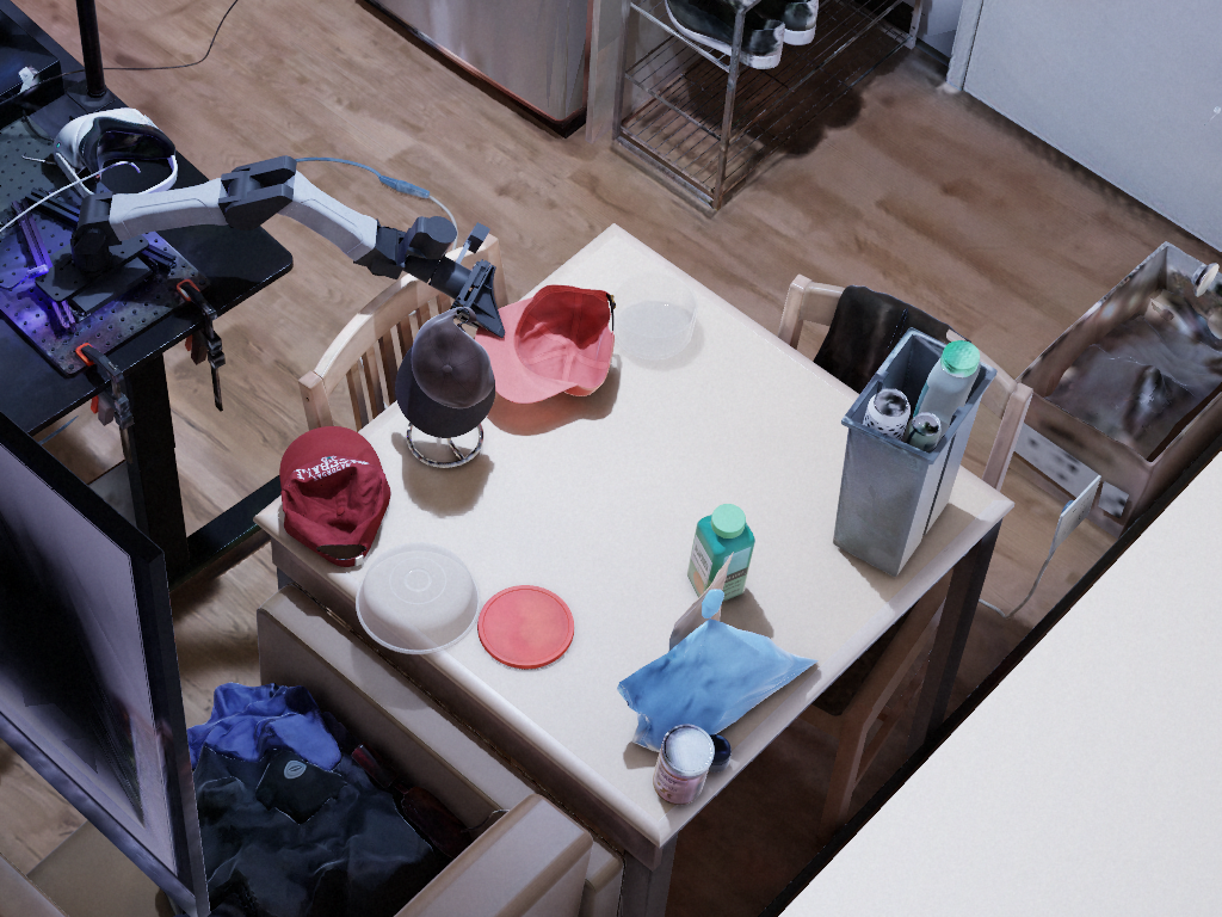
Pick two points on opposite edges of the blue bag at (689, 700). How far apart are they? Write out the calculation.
Actual size: about 25.3 cm
Opposite edges: (644, 747), (756, 634)
Apparent size = sqrt((756 - 644)^2 + (747 - 634)^2) = 159 px
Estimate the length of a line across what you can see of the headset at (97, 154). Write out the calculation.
Actual size: about 21.1 cm
Opposite edges: (54, 159), (175, 146)
Apparent size = sqrt((175 - 54)^2 + (159 - 146)^2) = 122 px
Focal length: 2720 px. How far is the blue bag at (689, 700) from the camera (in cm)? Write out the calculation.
Distance from the camera = focal length * actual size / apparent size = 2720 * 25.3 / 159 = 432.8 cm
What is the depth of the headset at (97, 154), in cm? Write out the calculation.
Distance from the camera = focal length * actual size / apparent size = 2720 * 21.1 / 122 = 470.4 cm
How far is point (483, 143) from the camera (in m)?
6.12
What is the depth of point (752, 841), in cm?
509.3
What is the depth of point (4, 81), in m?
4.83
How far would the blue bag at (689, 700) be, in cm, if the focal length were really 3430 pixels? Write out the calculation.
Distance from the camera = focal length * actual size / apparent size = 3430 * 25.3 / 159 = 545.8 cm
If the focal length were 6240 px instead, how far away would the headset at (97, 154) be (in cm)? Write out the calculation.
Distance from the camera = focal length * actual size / apparent size = 6240 * 21.1 / 122 = 1079.2 cm
